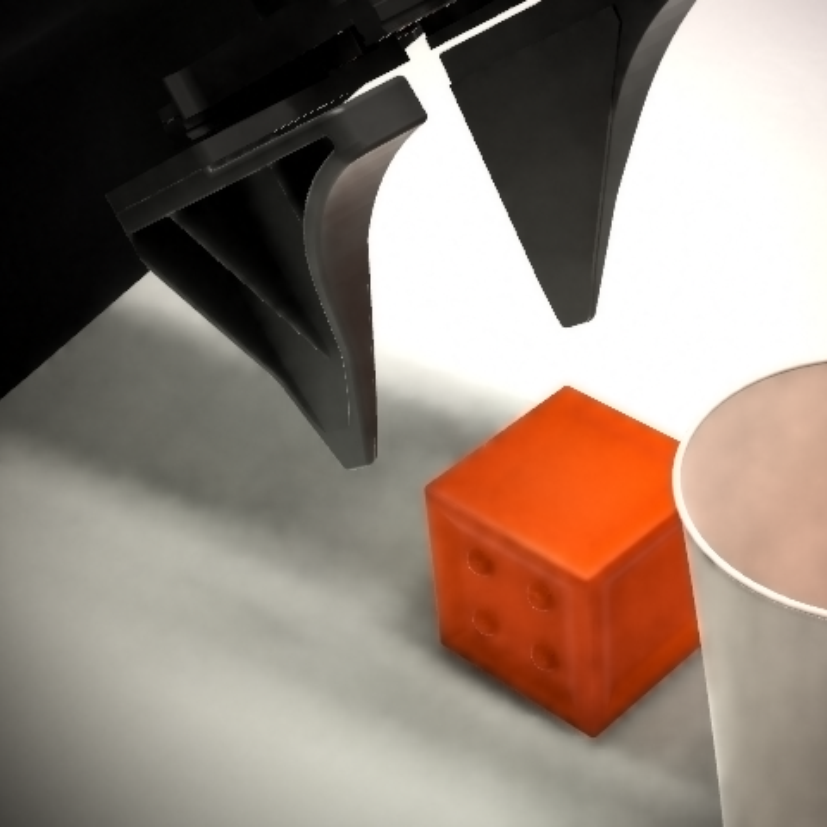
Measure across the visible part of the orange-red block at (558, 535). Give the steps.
Real size ≈ 8.4 cm
Edges: (545, 400), (579, 730)
Size in pixels = √((579 − 545)² + (730 − 400)²) = 332 px
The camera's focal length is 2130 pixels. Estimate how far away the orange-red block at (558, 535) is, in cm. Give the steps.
Distance = focal length × real size / size in pixels = 2130 × 8.4 / 332 = 53.9 cm
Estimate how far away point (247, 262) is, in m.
0.480
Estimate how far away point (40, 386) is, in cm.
65.5
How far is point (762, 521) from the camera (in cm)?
48.5
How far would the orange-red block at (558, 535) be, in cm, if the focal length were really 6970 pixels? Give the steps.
Distance = focal length × real size / size in pixels = 6970 × 8.4 / 332 = 176.3 cm
